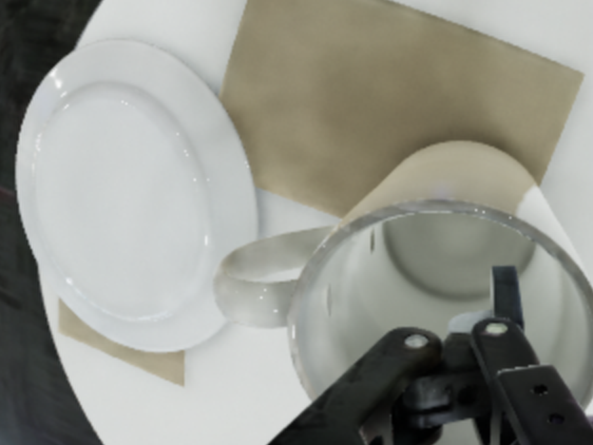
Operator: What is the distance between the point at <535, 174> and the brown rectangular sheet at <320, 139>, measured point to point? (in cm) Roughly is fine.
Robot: roughly 11cm
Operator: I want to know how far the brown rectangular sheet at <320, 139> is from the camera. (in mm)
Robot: roughly 260mm
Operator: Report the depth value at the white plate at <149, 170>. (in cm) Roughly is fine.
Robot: roughly 29cm
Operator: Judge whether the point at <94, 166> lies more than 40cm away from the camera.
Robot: nope
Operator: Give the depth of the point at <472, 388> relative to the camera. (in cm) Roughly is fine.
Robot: roughly 12cm
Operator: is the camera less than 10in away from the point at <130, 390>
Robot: nope
